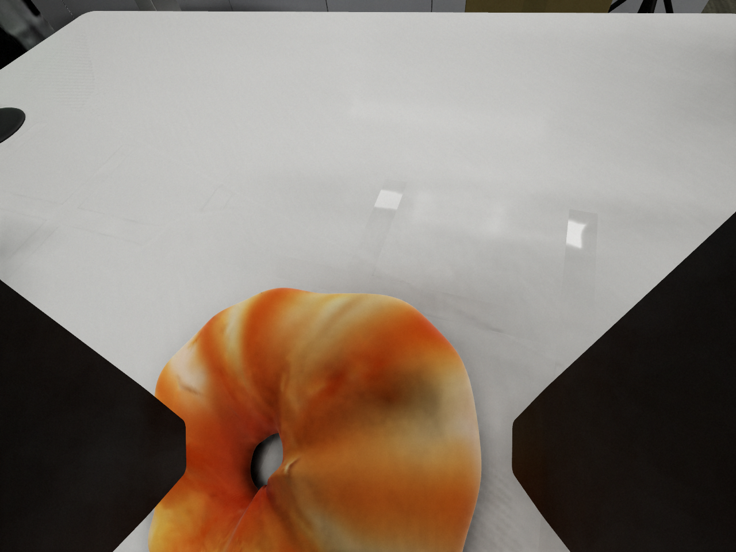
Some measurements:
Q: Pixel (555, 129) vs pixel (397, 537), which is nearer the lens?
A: pixel (397, 537)
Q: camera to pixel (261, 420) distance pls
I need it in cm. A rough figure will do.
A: 11 cm
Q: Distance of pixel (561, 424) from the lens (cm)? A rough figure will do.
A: 6 cm
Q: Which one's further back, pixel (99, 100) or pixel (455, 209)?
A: pixel (99, 100)
